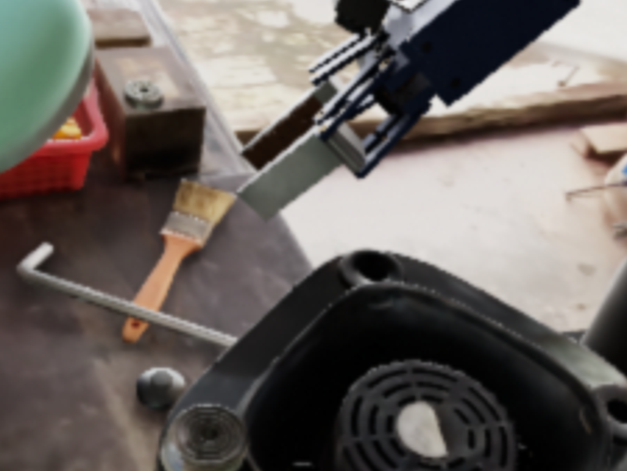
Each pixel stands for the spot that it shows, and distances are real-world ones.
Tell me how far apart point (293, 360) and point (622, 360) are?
610 millimetres

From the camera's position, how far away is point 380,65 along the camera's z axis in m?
0.439

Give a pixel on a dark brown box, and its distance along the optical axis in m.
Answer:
(135, 129), 0.832 m

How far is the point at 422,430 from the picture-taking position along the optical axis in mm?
424

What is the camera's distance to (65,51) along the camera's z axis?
12.06 inches

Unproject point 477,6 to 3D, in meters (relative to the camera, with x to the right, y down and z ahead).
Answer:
(0.078, -0.105, 0.416)

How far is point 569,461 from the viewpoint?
0.453 meters

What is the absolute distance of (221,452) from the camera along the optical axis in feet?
1.263

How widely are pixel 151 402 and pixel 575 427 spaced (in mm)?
334

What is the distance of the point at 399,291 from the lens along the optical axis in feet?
1.604

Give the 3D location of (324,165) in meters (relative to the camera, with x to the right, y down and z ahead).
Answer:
(0.008, -0.035, 0.461)

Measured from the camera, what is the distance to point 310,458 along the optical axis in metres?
0.468

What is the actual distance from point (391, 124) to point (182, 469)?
0.197m

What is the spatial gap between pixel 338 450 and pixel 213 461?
0.066 metres

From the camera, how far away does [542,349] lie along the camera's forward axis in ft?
1.538
